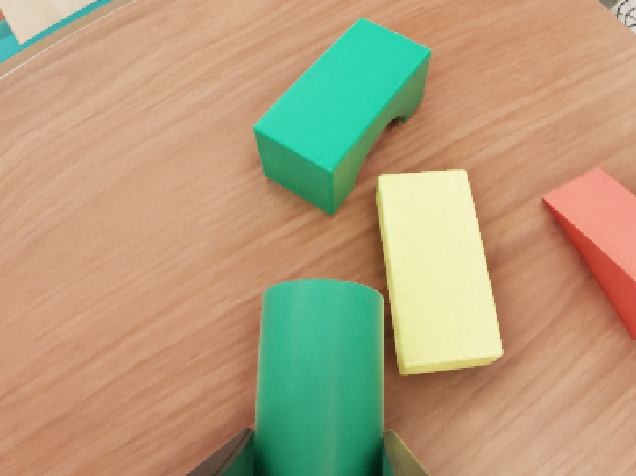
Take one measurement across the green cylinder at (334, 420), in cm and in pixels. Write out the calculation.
Physical size ~ 2.8 cm
Edges: (255, 420), (384, 421)
Size in pixels = sqrt((384 - 255)**2 + (421 - 420)**2) = 129 px
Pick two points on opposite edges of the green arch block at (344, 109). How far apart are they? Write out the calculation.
Physical size ~ 3.1 cm
Edges: (301, 76), (377, 135)
Size in pixels = sqrt((377 - 301)**2 + (135 - 76)**2) = 96 px
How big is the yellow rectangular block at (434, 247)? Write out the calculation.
Physical size ~ 6.1 cm
Edges: (425, 172), (451, 369)
Size in pixels = sqrt((451 - 425)**2 + (369 - 172)**2) = 199 px
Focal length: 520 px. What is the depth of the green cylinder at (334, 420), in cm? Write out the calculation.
Depth = focal length * physical size / size in pixels = 520 * 2.8 / 129 = 11.3 cm
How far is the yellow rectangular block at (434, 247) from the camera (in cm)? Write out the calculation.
Depth = focal length * physical size / size in pixels = 520 * 6.1 / 199 = 15.9 cm
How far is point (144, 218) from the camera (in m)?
0.170
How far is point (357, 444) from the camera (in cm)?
10.2
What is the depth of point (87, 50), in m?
0.200
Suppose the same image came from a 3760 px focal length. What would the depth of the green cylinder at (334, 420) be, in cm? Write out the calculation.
Depth = focal length * physical size / size in pixels = 3760 * 2.8 / 129 = 81.6 cm
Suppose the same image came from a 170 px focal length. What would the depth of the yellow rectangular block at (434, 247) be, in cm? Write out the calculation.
Depth = focal length * physical size / size in pixels = 170 * 6.1 / 199 = 5.2 cm
